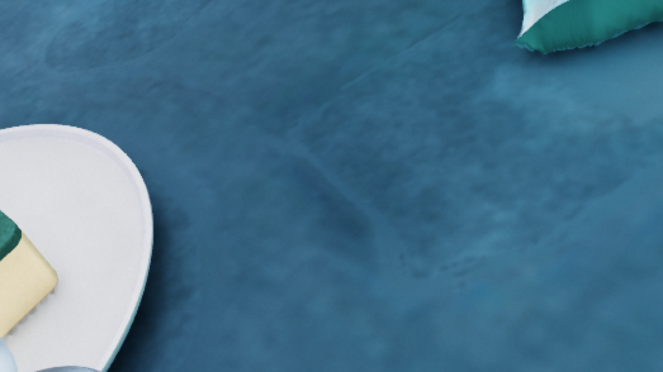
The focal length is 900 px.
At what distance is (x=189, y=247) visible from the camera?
331 mm

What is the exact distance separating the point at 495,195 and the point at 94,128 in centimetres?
19.4

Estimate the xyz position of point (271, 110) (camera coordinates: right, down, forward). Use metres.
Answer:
(-0.025, -0.031, 0.371)

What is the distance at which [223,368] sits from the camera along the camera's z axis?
287mm

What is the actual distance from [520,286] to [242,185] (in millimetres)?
118

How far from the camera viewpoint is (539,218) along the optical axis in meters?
0.290

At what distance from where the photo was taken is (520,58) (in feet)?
1.128

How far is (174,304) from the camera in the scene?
1.028 ft

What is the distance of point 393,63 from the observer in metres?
0.366

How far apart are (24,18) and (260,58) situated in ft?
0.604

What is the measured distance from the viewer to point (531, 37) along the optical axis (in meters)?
0.330

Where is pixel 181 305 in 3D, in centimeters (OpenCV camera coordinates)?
(-5.3, 4.2, 31.2)

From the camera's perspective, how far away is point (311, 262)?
307 millimetres

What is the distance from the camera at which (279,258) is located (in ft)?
1.026

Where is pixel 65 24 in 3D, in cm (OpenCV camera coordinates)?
(-14.5, -8.8, 48.4)
